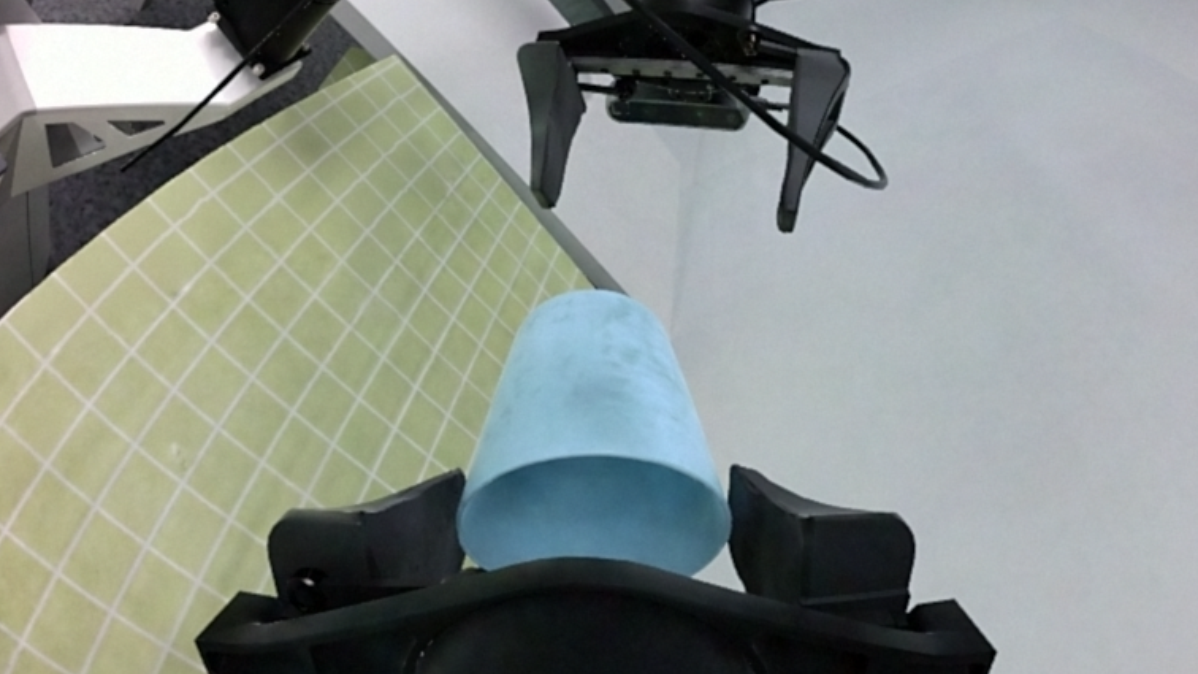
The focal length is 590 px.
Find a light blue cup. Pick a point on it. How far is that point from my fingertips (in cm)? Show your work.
Where the fingertips would meet: at (593, 505), depth: about 17.1 cm
Light blue cup: at (612, 375), depth: about 15.6 cm
Forward = object depth - fingertip depth = 15.6 - 17.1 = -1.5 cm
Right of the fingertips: about 0.5 cm
Down from the fingertips: about -3.8 cm
Straight-line distance = sqrt(forward^2 + right^2 + down^2) = sqrt((-1.5)^2 + 0.5^2 + (-3.8)^2) = 4.1 cm
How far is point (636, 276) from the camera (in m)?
0.91
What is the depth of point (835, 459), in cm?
57.4
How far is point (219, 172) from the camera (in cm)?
37.4
